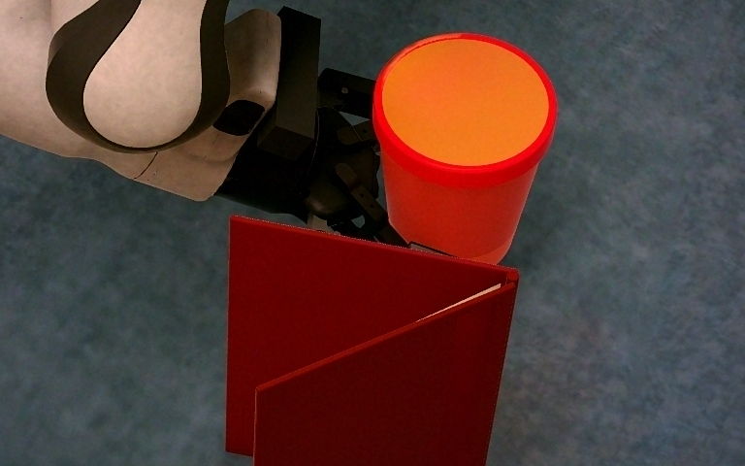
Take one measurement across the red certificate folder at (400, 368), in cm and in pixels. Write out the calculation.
Actual size ≈ 16.0 cm
Edge pixels: (227, 337), (499, 386)
Size in pixels = √((499 − 227)² + (386 − 337)²) = 276 px
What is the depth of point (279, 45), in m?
1.557
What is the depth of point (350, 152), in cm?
164.5
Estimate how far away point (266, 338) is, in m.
1.516
